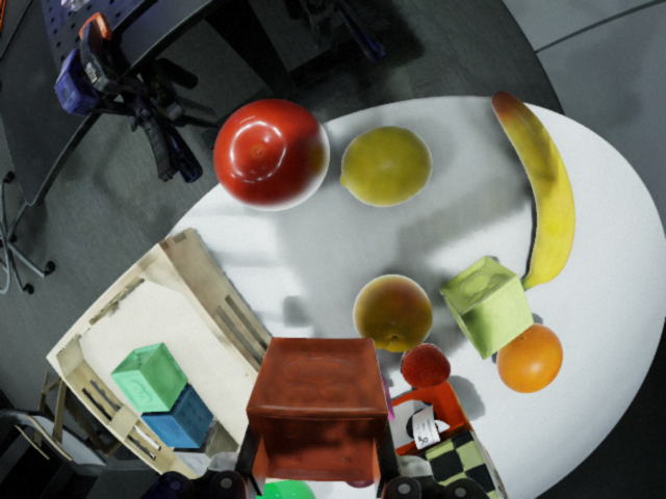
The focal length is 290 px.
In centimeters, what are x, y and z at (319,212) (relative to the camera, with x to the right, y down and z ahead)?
(-1.0, -2.9, 22.3)

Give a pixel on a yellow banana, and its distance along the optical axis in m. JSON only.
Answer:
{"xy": [555, 252], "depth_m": 0.193}

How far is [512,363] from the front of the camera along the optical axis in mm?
210

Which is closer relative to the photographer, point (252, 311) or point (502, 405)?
point (252, 311)

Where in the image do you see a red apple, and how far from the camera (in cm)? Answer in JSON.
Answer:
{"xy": [267, 160], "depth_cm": 14.6}

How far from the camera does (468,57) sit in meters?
0.789

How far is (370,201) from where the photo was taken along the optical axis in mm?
181

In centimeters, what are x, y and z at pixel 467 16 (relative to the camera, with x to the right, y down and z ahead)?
(49.9, -86.5, 73.3)

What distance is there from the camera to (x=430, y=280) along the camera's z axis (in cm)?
23.9

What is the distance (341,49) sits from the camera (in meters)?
0.708

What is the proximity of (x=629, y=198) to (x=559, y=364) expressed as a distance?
223 mm

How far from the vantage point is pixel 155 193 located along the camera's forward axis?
94.9 cm

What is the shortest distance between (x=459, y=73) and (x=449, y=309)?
0.940 m

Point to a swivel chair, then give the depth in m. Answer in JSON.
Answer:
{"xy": [9, 245], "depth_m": 0.845}

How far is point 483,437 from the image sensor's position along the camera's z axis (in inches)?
12.19

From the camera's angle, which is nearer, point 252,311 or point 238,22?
point 252,311

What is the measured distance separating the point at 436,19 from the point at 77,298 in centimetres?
209.2

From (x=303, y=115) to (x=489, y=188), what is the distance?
0.164m

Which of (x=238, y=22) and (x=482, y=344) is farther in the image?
(x=238, y=22)

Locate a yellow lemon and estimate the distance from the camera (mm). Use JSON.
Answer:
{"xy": [392, 175], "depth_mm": 162}

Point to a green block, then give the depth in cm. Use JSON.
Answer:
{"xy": [159, 374], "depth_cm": 23.7}

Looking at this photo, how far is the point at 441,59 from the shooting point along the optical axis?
0.798 m
